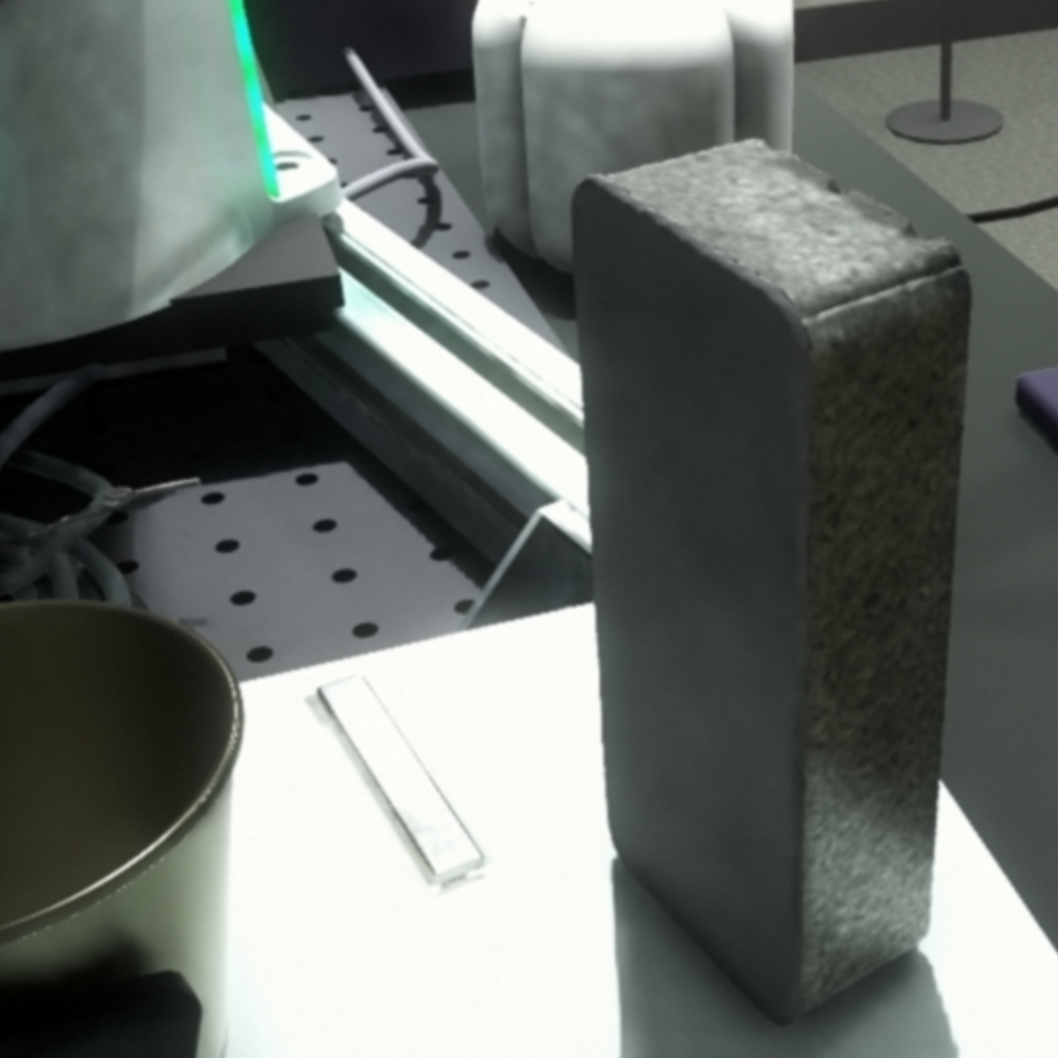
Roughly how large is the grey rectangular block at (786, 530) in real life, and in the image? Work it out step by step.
Actual span ≈ 12.9 cm
Opposite edges: (764, 143), (815, 1004)
Span in the image = √((815 - 764)² + (1004 - 143)²) = 863 px
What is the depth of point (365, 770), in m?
0.339
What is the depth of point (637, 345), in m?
0.254
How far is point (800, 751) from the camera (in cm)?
25.7
